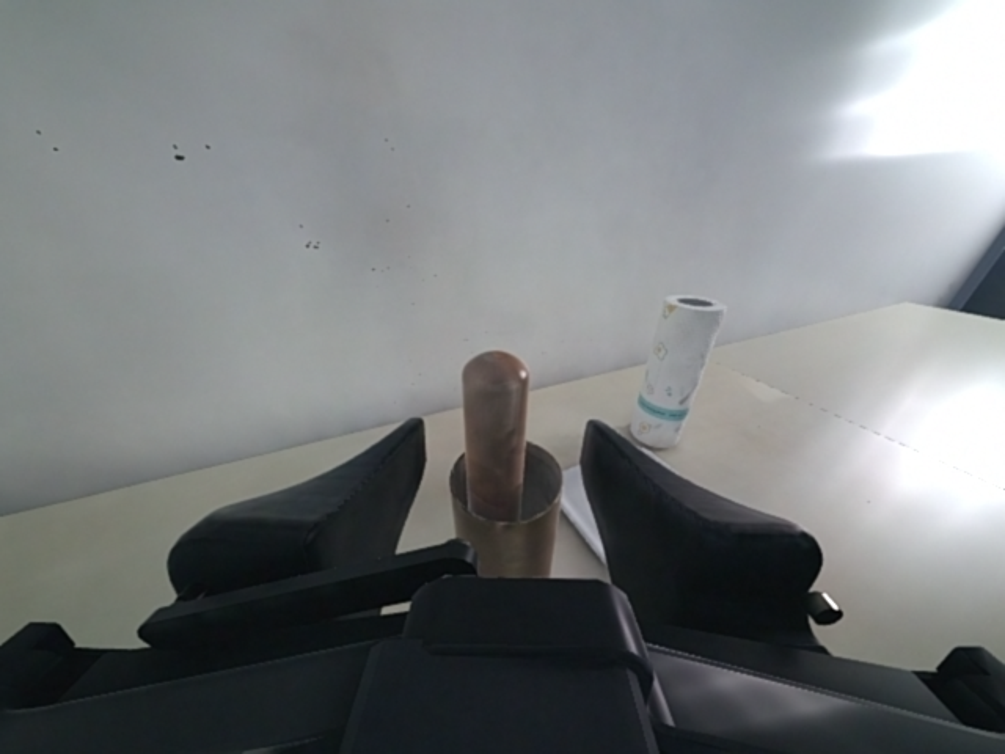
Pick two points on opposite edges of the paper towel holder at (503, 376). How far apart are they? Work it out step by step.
Real size ~ 2.4 cm
Edge pixels: (464, 435), (526, 435)
Apparent size = 526 - 464 = 62 px
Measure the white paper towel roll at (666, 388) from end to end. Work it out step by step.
Real size ~ 25.0 cm
Edge pixels: (648, 444), (697, 297)
Apparent size = sqrt((697 - 648)**2 + (444 - 297)**2) = 155 px
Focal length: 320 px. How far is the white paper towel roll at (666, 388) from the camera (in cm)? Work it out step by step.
Distance from the camera = focal length * real size / apparent size = 320 * 25.0 / 155 = 51.6 cm
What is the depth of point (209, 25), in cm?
31.4
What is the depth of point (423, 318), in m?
0.54
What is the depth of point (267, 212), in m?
0.39
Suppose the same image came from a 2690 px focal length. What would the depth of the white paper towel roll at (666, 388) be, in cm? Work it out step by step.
Distance from the camera = focal length * real size / apparent size = 2690 * 25.0 / 155 = 433.9 cm
